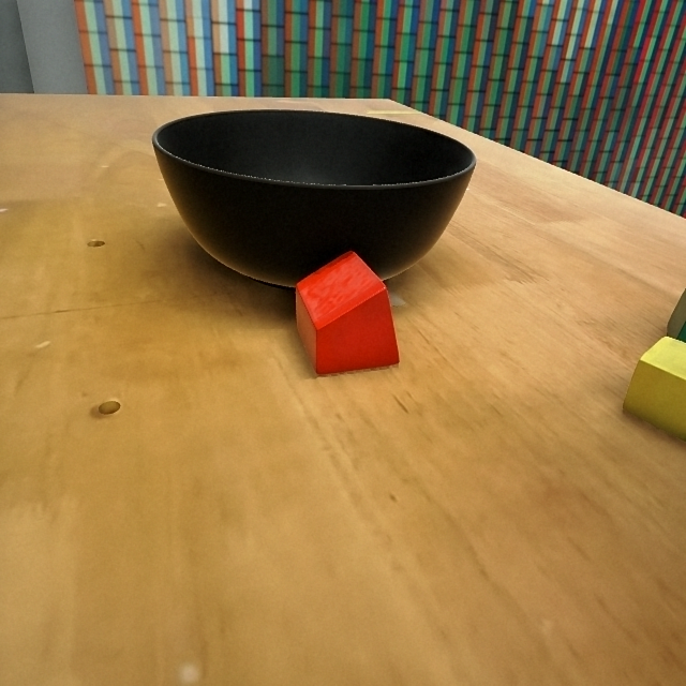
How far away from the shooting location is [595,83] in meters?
1.128

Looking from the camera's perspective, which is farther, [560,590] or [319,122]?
[319,122]

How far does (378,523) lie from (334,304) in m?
0.090

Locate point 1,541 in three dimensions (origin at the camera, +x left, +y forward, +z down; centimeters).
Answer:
(9.4, 14.8, 5.5)

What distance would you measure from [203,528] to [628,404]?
168mm

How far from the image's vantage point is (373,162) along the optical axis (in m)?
0.366

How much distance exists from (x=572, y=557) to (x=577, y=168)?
124.0 cm

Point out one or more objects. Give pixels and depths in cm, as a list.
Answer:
- black bowl (262, 224): 23.7 cm
- red block (360, 337): 21.9 cm

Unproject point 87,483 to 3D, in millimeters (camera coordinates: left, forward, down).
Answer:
(79, 167, 44)

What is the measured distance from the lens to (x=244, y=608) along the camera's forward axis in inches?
5.41

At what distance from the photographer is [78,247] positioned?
0.313 m

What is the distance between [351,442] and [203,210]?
13.0 cm

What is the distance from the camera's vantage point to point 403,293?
0.961 ft

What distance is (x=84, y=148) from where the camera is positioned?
19.42 inches

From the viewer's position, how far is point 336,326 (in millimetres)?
213

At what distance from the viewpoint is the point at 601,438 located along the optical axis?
0.665 ft

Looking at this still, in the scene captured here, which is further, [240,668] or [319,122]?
[319,122]

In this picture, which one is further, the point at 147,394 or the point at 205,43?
the point at 205,43
